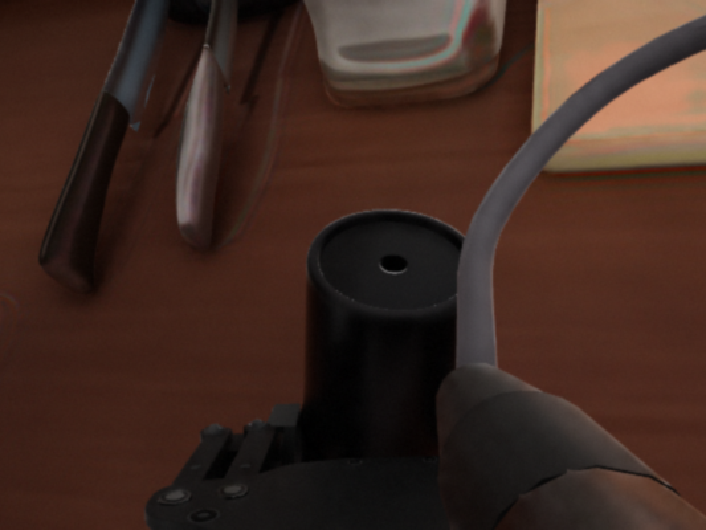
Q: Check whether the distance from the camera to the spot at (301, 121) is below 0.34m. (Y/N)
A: N
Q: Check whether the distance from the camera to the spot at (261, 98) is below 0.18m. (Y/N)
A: N
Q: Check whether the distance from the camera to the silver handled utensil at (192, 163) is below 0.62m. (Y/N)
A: Y
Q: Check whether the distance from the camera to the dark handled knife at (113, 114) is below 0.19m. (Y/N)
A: N
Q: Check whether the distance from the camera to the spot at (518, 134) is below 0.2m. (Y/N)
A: N
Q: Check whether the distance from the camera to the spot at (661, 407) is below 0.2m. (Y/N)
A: N
